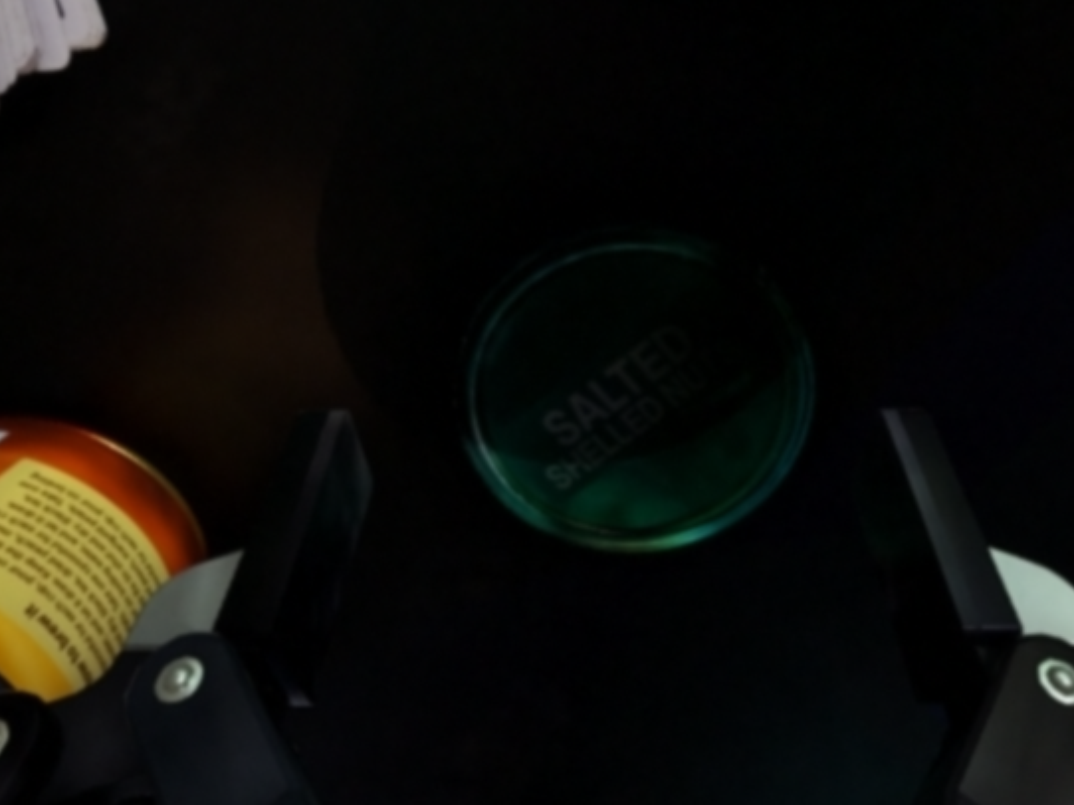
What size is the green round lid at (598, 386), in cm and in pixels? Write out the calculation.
True size ≈ 8.6 cm
Edge pixels: (456, 386), (813, 386)
Apparent size = 813 − 456 = 357 px
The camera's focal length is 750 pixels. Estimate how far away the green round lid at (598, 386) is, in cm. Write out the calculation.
Distance = focal length × true size ÷ apparent size = 750 × 8.6 ÷ 357 = 18.1 cm
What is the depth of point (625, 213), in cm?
16.9
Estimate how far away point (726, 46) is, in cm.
15.6
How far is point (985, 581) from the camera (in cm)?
9.6
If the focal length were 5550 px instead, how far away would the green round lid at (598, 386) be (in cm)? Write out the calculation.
Distance = focal length × true size ÷ apparent size = 5550 × 8.6 ÷ 357 = 133.7 cm
